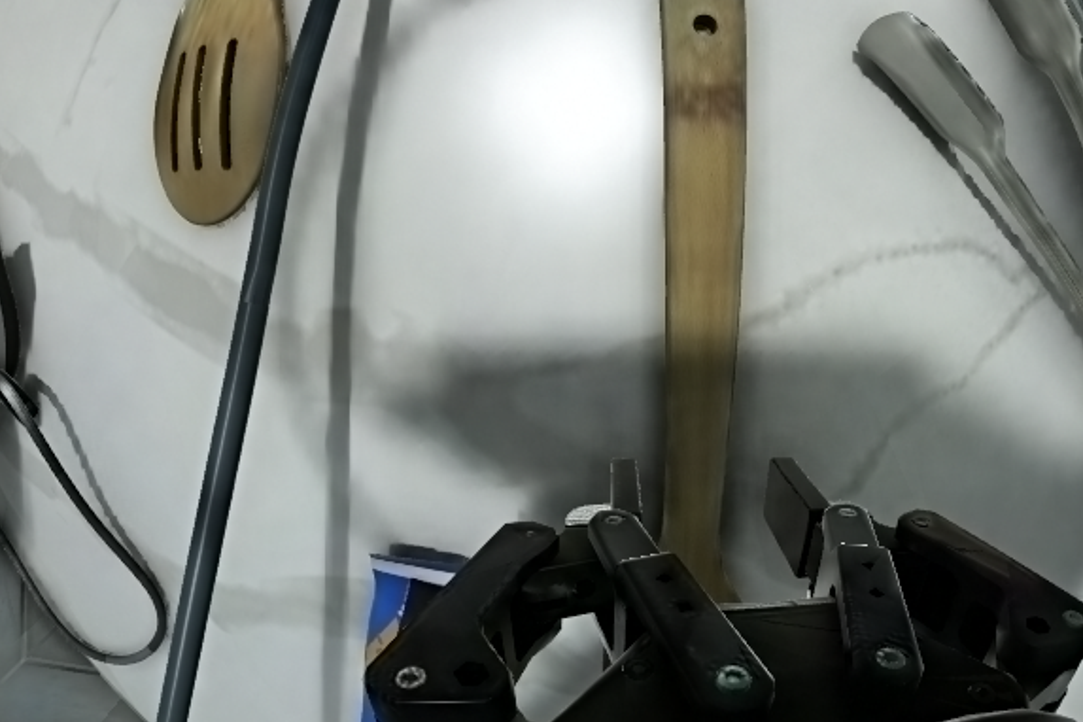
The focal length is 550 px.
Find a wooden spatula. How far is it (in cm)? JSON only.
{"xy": [704, 318], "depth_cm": 15.6}
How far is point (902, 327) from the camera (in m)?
0.166
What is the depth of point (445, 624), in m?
0.086
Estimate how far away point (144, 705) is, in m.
0.230
